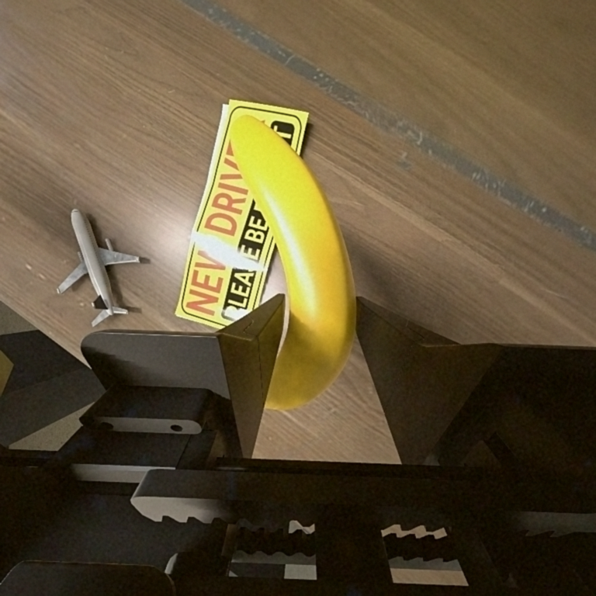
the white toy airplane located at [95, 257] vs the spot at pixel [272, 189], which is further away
white toy airplane located at [95, 257]
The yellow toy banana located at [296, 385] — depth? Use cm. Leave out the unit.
9.6
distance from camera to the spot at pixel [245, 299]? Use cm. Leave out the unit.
23.8
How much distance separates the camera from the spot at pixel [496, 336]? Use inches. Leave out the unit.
8.7
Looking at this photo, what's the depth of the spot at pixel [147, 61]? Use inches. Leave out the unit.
9.5
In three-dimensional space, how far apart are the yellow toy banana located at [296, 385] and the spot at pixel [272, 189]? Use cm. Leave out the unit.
9.3
